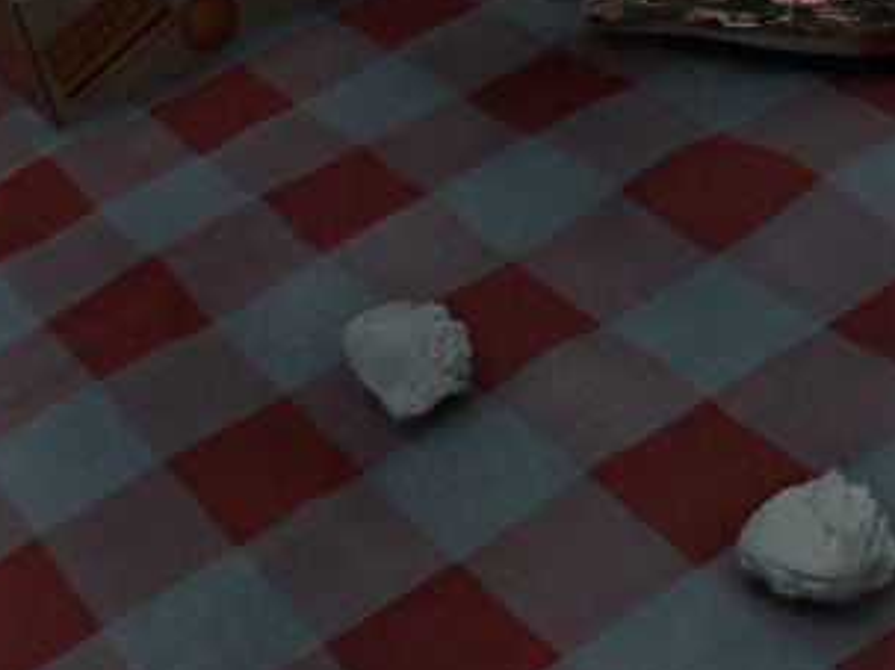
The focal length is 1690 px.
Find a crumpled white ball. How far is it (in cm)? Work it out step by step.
Location: (819, 565)
Endpoints: (754, 578), (884, 513)
Apparent size = √((884 - 754)² + (578 - 513)²) = 145 px
Physical size ≈ 3.3 cm
Depth = focal length × physical size / apparent size = 1690 × 3.3 / 145 = 38.5 cm
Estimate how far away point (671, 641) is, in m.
0.384
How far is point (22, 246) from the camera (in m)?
0.566
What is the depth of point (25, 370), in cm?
51.0
